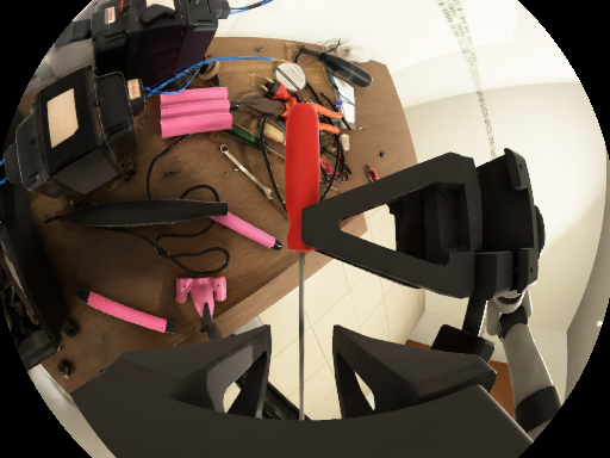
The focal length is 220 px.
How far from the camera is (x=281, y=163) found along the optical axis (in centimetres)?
36.6

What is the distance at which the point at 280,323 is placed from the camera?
1.26 m

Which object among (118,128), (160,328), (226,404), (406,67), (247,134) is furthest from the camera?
(226,404)

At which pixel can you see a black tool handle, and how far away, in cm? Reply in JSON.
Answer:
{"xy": [138, 210], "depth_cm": 19.7}

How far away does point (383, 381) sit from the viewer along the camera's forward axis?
3.5 cm

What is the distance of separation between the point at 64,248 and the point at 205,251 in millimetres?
214

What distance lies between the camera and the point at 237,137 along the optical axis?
300 millimetres

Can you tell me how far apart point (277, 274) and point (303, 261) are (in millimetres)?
285

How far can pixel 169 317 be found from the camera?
0.25m

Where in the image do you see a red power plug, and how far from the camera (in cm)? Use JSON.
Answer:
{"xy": [275, 93], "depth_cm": 33.0}

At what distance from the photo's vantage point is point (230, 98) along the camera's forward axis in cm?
29.6

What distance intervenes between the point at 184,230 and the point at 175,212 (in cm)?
5.0

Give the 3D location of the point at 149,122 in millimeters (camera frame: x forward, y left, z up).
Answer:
(220, 218, 149)

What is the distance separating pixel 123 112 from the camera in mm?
125

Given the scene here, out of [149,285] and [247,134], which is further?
[247,134]

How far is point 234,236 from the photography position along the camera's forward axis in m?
0.32

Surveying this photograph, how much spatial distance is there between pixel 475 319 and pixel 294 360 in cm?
153.5

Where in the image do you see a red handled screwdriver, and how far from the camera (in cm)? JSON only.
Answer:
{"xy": [300, 153], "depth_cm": 9.0}

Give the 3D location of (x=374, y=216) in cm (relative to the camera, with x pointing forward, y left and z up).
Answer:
(188.1, -63.2, 11.3)

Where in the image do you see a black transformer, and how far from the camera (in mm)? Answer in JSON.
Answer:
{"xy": [94, 121], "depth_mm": 101}

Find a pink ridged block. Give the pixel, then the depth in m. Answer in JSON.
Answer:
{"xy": [197, 112], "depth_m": 0.248}

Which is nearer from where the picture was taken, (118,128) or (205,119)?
(118,128)
